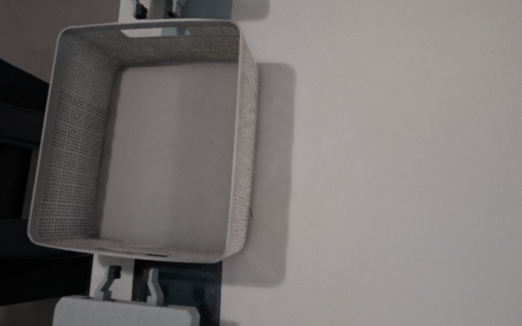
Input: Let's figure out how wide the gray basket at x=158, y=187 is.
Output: approx. 12.4 in
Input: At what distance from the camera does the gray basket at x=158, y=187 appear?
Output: approx. 29.1 in
